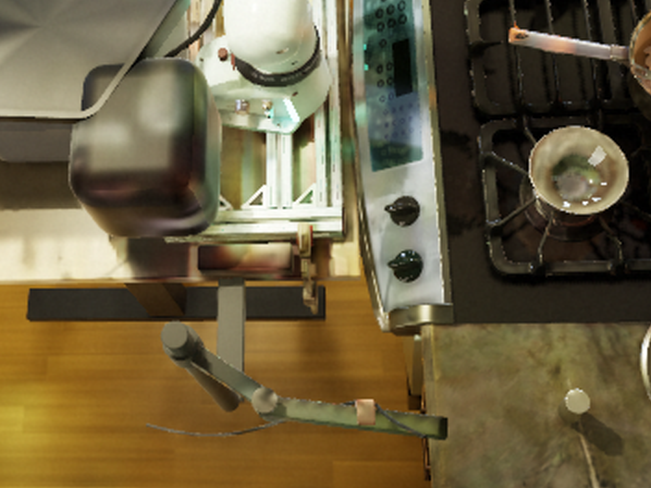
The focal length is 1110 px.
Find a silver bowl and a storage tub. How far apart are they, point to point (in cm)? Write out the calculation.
Silver bowl: at (566, 158), depth ≈ 150.4 cm
Storage tub: at (17, 146), depth ≈ 175.3 cm
Offset in the image plane ≈ 78.1 cm
Depth offset = 175.3 - 150.4 = 24.9 cm
Total distance = sqrt(offset in the image plane^2 + depth offset^2) = sqrt(78.1^2 + 24.9^2) = 82.0 cm
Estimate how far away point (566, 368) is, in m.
1.455
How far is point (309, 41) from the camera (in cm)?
158.6
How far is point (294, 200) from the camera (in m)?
1.724
